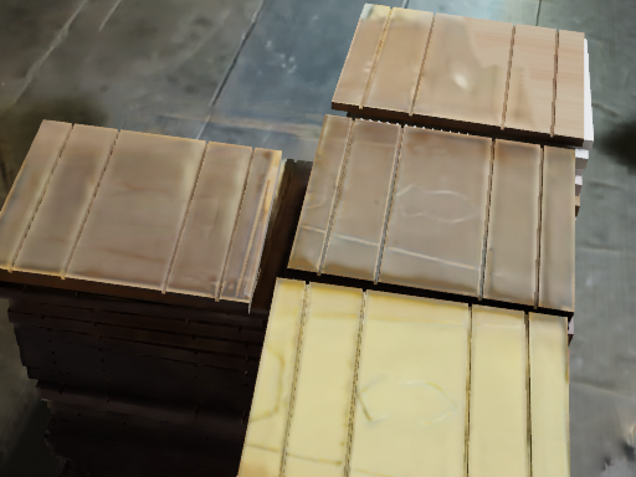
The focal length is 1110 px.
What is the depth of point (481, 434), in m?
0.48
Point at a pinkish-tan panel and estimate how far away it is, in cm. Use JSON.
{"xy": [434, 55], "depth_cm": 65.9}
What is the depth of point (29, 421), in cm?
91.6
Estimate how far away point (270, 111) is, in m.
1.24
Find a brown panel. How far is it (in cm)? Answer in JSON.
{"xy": [150, 220], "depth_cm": 57.8}
